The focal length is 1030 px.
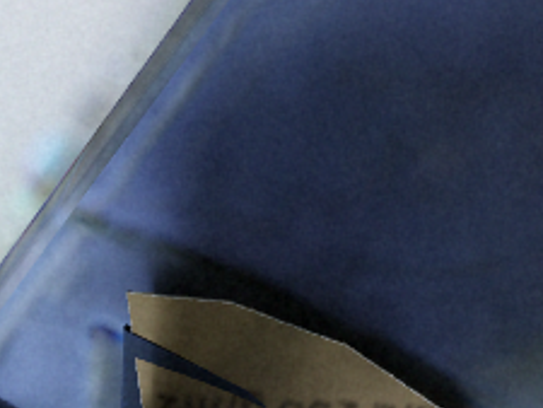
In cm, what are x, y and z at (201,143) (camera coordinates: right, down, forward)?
(-1.1, -0.9, 16.2)

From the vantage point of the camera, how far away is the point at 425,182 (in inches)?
6.37

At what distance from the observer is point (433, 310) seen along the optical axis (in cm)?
17.5

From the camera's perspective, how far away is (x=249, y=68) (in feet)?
0.506

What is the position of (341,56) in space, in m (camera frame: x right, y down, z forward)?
(0.010, -0.022, 0.152)

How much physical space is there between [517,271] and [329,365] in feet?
0.116

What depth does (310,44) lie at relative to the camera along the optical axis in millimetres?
151

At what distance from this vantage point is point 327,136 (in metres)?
0.159

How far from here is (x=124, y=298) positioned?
179mm

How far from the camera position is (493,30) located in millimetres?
147

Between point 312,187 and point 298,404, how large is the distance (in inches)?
1.58

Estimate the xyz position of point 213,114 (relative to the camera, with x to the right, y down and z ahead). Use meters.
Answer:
(-0.009, -0.014, 0.159)

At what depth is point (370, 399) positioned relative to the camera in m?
0.179

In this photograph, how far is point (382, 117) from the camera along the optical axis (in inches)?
6.16
